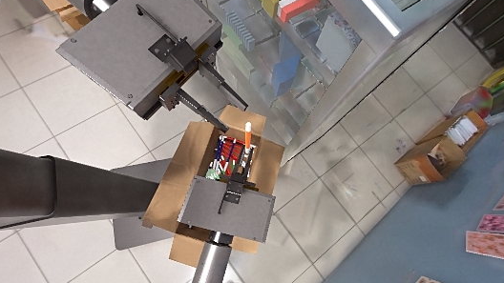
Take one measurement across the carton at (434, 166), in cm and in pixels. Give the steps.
Actual size ≈ 33.0 cm
Opposite edges: (414, 145), (447, 179)
Size in the image = sqrt((447 - 414)^2 + (179 - 145)^2) = 47 px
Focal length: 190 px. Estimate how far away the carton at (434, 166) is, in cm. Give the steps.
Depth = focal length * actual size / size in the image = 190 * 33.0 / 47 = 133.4 cm
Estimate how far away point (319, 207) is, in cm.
129.4
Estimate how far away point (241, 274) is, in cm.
115.6
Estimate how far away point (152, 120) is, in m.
1.27
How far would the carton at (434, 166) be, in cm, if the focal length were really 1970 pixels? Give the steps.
Depth = focal length * actual size / size in the image = 1970 * 33.0 / 47 = 1383.2 cm
